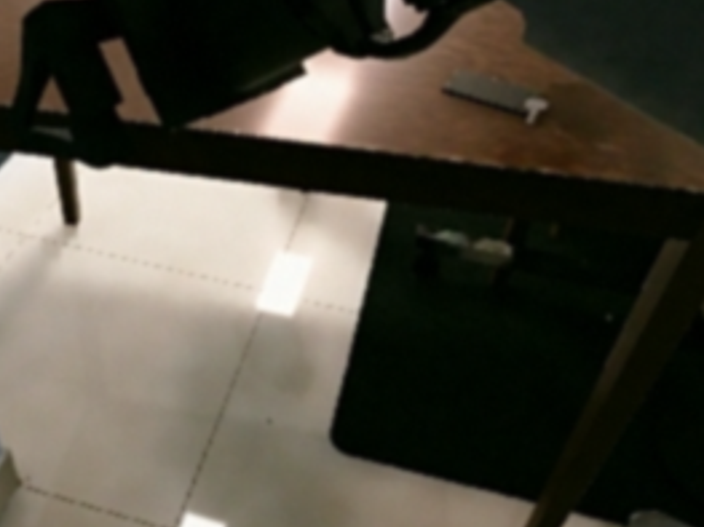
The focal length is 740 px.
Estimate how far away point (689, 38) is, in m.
0.19
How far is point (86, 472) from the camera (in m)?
1.30
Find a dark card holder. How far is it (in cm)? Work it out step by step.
Position in the image: (459, 84)
Edge pixels: (452, 77), (543, 111)
Span in the image = √((543 - 452)² + (111 - 77)²) = 97 px
Actual span ≈ 11.4 cm
Distance = focal length · actual span / span in the image = 740 · 11.4 / 97 = 87.0 cm
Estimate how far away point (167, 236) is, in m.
1.80
